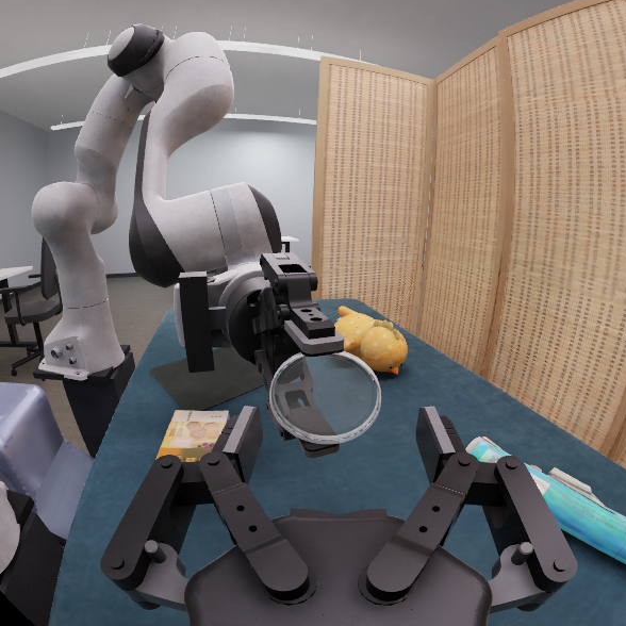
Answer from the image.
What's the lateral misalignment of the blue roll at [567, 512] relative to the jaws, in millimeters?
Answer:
Best guess: 239 mm to the right.
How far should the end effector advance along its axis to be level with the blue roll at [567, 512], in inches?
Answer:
The blue roll at [567, 512]: 0.8 in.
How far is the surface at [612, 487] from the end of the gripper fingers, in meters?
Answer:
roughly 0.431 m
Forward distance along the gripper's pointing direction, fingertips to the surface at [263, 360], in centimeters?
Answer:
About 8.1 cm along the axis.
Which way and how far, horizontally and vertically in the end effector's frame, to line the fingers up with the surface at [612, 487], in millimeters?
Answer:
It's 367 mm to the right and 220 mm down in the gripper's frame.
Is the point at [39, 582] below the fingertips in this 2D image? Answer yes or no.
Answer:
Yes.
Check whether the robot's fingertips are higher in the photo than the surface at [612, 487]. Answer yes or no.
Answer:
Yes.
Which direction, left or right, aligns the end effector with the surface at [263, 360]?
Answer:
Left, no doubt.
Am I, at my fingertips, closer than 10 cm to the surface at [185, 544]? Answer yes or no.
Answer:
no
